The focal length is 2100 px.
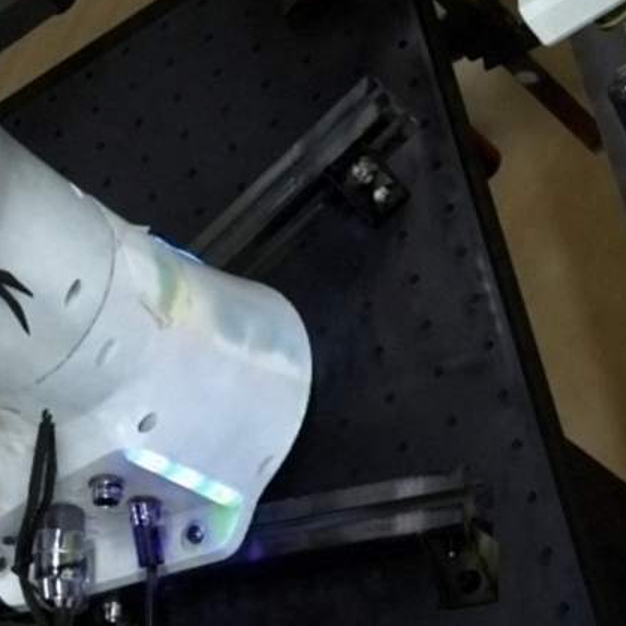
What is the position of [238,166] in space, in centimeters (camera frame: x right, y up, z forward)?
(-4.3, 8.4, 121.1)

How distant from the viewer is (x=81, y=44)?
2578mm

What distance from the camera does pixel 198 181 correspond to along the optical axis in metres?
1.226

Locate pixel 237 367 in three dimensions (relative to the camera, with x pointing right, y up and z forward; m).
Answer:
(-0.037, -0.027, 1.033)

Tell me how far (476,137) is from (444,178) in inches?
9.36

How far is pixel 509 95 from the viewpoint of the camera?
215.7 cm

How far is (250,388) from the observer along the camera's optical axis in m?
1.038

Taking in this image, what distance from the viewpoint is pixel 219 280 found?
1.057m

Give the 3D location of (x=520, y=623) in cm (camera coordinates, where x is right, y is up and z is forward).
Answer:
(9.6, -14.4, 97.7)

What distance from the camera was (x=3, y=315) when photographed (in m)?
0.934

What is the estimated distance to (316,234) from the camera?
1.154 metres

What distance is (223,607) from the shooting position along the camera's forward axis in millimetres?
1083

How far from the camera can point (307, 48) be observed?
1219mm
